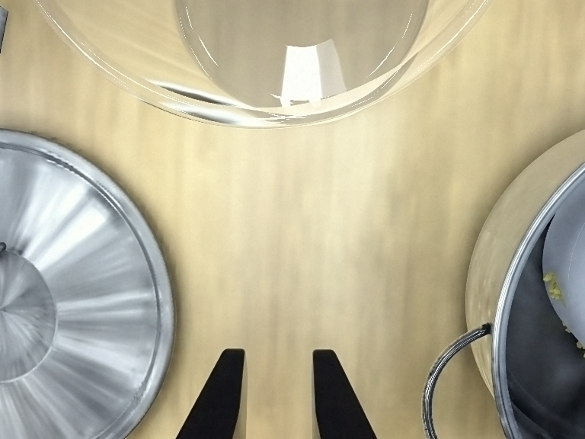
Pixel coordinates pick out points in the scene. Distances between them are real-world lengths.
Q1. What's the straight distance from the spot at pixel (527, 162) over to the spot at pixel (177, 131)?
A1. 4.4 inches.

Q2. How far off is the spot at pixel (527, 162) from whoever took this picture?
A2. 7.6 inches.

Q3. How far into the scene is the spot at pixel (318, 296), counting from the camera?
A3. 8.1 inches.

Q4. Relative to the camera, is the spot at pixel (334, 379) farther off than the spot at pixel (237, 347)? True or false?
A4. False.

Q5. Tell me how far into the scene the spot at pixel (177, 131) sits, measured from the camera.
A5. 7.9 inches.

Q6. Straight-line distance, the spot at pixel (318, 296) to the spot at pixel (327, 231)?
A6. 0.9 inches.

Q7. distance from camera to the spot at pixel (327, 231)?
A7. 7.9 inches.

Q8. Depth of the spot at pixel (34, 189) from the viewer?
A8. 7.9 inches.

